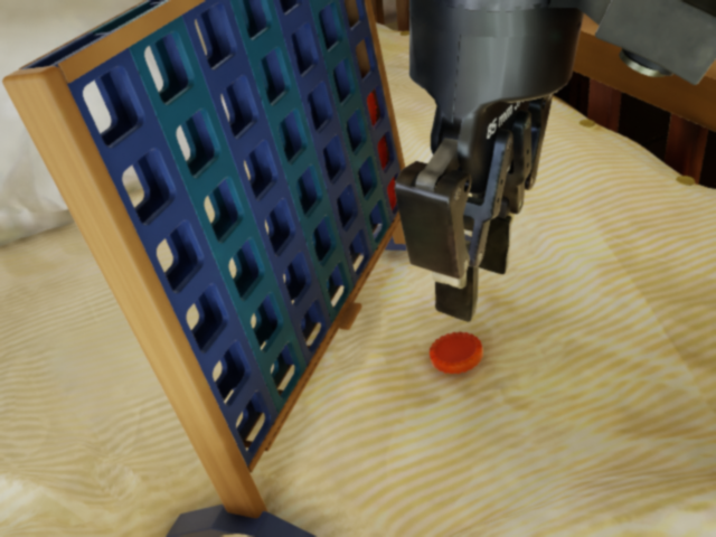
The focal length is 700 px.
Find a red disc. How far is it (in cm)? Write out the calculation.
Position in the image: (449, 357)
Endpoints: (429, 352), (483, 352)
Size in the image = 483 - 429 = 54 px
Real size: about 3.2 cm
Depth = focal length * real size / size in the image = 700 * 3.2 / 54 = 41.5 cm
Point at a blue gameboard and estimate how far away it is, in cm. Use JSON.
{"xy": [286, 62], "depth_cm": 34.5}
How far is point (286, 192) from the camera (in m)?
0.349
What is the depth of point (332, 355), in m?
0.450
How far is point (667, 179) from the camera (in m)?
0.549
